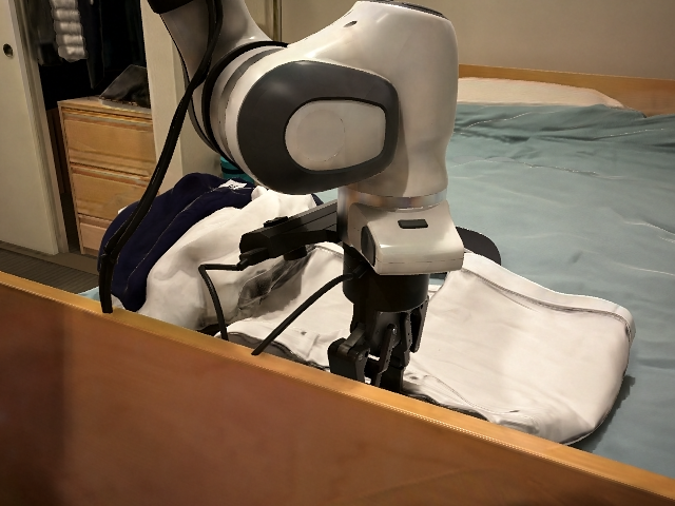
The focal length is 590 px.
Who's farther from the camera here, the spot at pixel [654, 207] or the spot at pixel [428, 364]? the spot at pixel [654, 207]
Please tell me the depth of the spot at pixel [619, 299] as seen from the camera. approximately 35.7 inches
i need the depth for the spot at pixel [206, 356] approximately 16.6 inches
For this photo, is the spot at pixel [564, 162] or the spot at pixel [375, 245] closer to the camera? the spot at pixel [375, 245]
